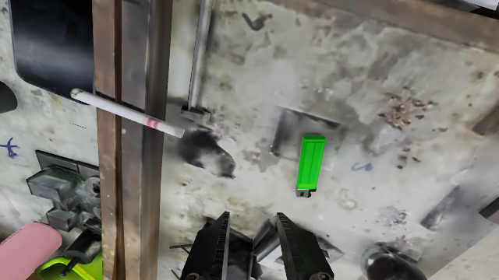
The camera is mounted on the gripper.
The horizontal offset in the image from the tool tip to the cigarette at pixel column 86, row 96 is 0.13 m to the left.
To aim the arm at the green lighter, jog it 0.06 m to the right and 0.01 m up.
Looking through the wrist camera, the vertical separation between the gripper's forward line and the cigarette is 0.08 m up.
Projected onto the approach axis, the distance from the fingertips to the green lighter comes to 0.08 m.
